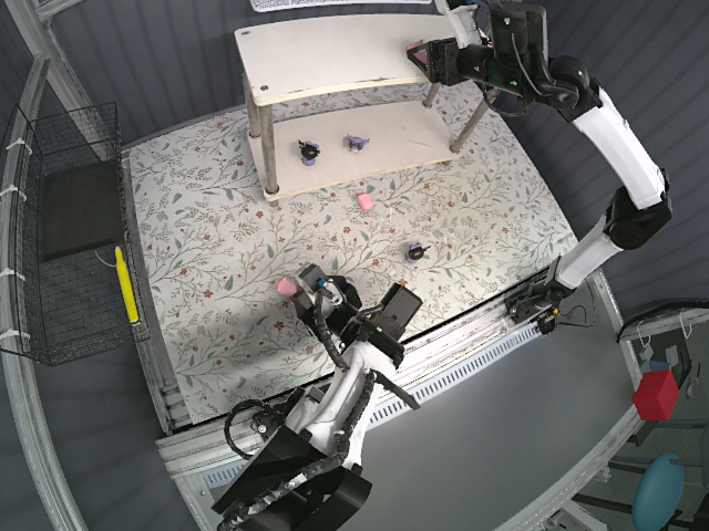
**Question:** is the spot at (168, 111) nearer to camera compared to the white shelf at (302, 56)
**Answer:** Nope.

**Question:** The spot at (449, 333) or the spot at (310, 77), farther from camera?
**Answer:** The spot at (449, 333).

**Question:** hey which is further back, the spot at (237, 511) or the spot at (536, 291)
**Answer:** The spot at (536, 291).

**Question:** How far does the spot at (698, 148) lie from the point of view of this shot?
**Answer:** 44.4 cm.

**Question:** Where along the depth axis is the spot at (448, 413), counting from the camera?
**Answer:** 66.0 cm.

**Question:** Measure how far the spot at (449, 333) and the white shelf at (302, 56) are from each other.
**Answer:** 61.0 cm.

